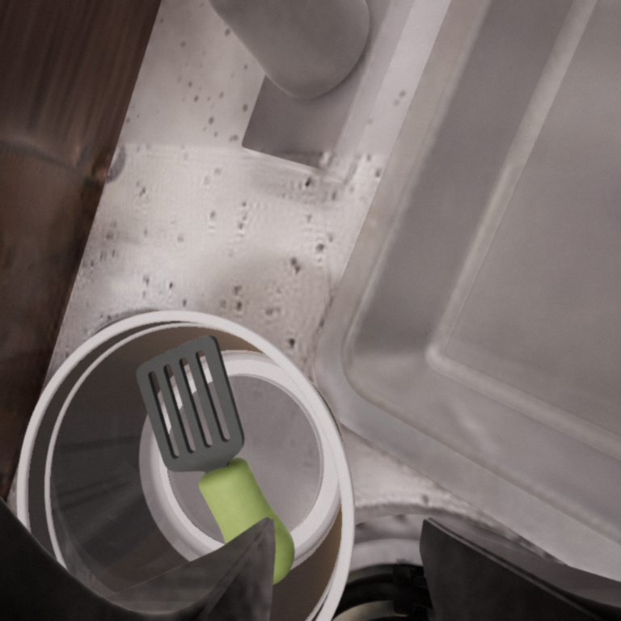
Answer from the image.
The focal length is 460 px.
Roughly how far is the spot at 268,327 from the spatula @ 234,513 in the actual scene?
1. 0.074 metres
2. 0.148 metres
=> 1
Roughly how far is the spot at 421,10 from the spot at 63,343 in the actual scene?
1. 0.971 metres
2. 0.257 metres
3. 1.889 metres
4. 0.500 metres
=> 2
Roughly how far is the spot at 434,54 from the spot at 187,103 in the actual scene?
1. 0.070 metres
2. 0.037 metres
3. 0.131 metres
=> 3
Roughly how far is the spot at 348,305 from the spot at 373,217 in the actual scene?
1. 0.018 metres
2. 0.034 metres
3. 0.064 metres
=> 2
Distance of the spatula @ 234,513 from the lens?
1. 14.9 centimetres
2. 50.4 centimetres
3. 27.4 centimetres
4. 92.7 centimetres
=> 1
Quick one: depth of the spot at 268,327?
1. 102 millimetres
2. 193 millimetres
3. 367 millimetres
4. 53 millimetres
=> 2
